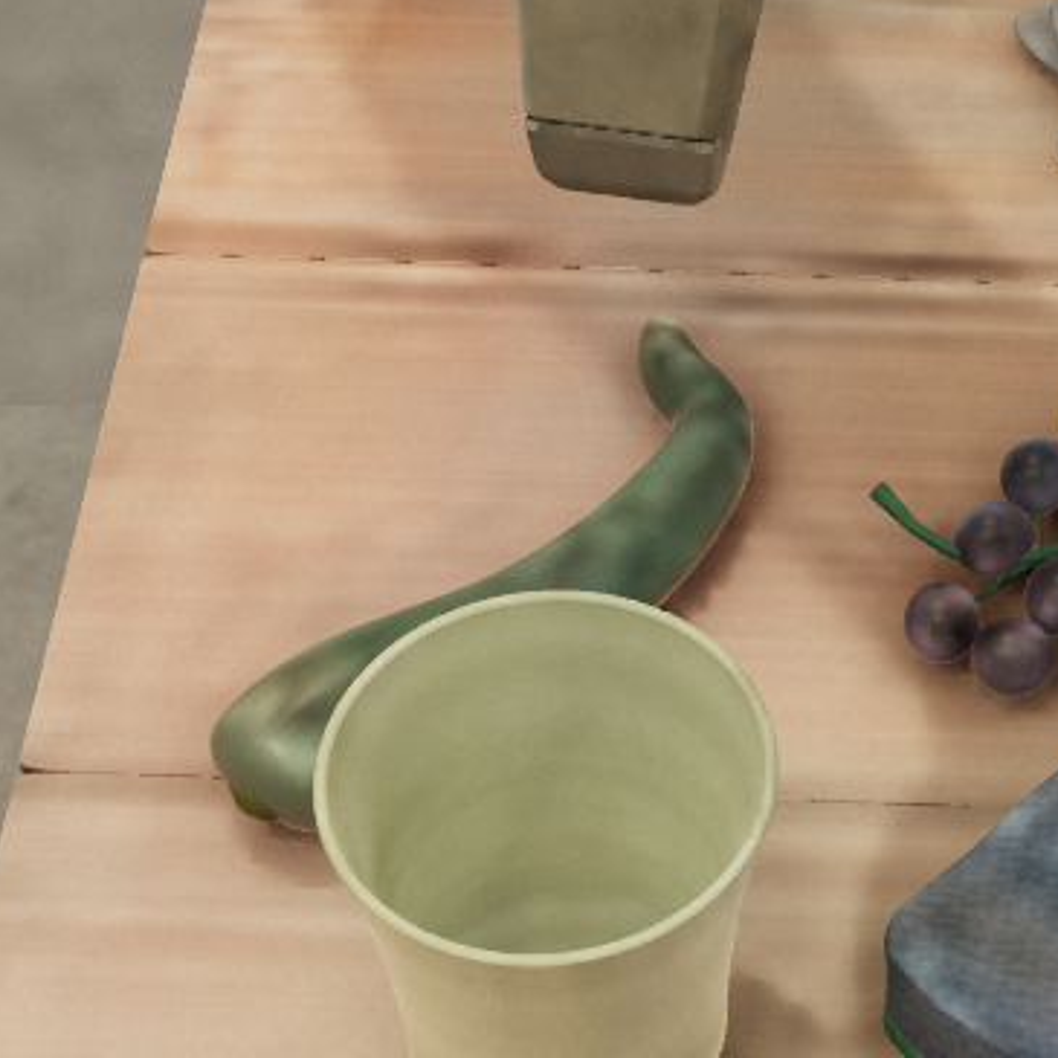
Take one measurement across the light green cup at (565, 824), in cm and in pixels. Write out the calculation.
Actual size: about 7.7 cm
Edge pixels: (316, 824), (768, 824)
Apparent size = 768 - 316 = 452 px
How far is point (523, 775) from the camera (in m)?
0.67
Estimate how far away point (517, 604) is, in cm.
64.2
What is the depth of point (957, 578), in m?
0.75
